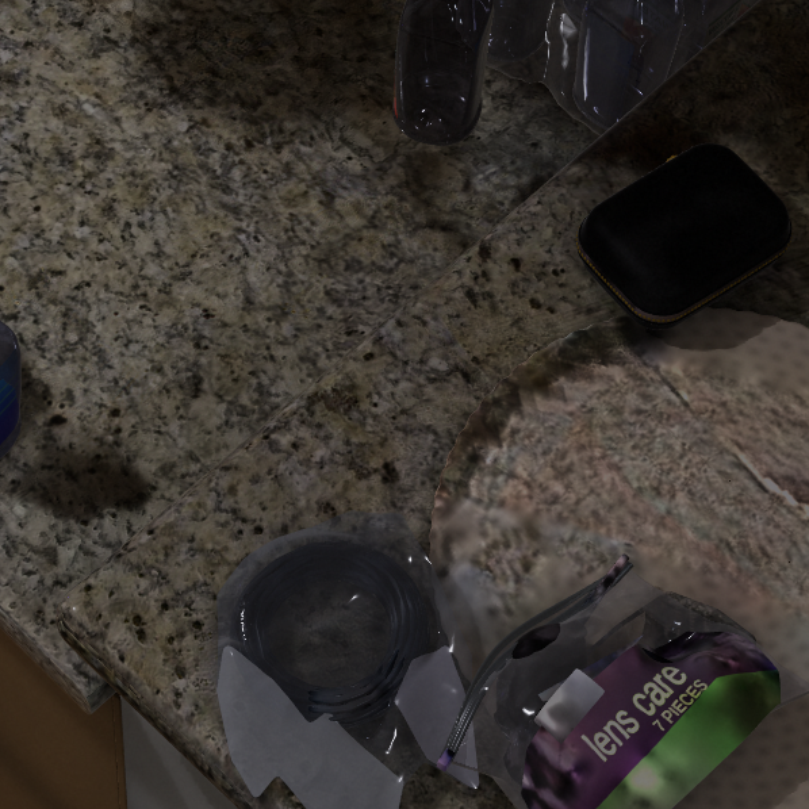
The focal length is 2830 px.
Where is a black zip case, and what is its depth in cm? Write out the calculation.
Location: (670, 259)
Endpoints: (603, 288), (765, 182)
Span in the image = √((765 − 603)² + (288 − 182)²) = 194 px
Actual span ≈ 13.7 cm
Distance from the camera = focal length × actual span ÷ span in the image = 2830 × 13.7 ÷ 194 = 199.9 cm
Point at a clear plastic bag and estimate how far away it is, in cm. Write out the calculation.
Location: (547, 717)
Endpoints: (526, 620), (689, 792)
Span in the image = √((689 − 526)² + (792 − 620)²) = 237 px
Actual span ≈ 15.2 cm
Distance from the camera = focal length × actual span ÷ span in the image = 2830 × 15.2 ÷ 237 = 181.5 cm
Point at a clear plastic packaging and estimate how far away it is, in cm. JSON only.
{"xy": [383, 678], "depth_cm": 179.5}
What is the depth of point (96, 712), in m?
2.043
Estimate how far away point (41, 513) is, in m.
2.011
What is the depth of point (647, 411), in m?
1.936
